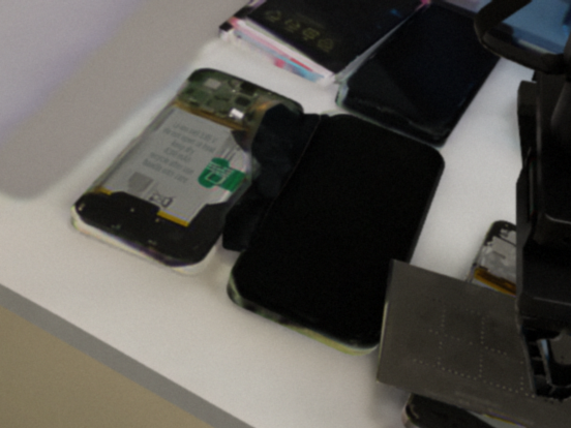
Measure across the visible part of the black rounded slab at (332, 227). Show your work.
Actual size ≈ 8.0 cm
Opposite edges: (272, 203), (411, 259)
Size in pixels = √((411 − 272)² + (259 − 203)²) = 150 px
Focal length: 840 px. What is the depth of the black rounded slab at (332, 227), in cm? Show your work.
Distance from the camera = focal length × actual size / size in pixels = 840 × 8.0 / 150 = 44.8 cm
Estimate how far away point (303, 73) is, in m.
0.560
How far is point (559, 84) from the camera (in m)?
0.334
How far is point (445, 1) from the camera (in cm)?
63.1
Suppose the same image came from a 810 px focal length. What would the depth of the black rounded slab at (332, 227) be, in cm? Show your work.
Distance from the camera = focal length × actual size / size in pixels = 810 × 8.0 / 150 = 43.2 cm
